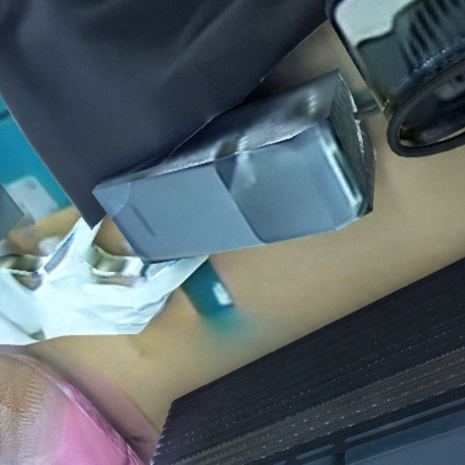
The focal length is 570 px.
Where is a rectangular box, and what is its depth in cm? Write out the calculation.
Position in the image: (174, 213)
Edge pixels: (123, 235), (369, 136)
Size in the image = sqrt((369 - 123)**2 + (235 - 136)**2) = 265 px
Actual size ~ 13.6 cm
Distance = focal length * actual size / size in the image = 570 * 13.6 / 265 = 29.3 cm
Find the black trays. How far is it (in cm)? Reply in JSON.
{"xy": [433, 351], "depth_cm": 28.6}
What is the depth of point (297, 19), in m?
0.235
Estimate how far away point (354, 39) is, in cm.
21.9
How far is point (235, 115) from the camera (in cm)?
28.7
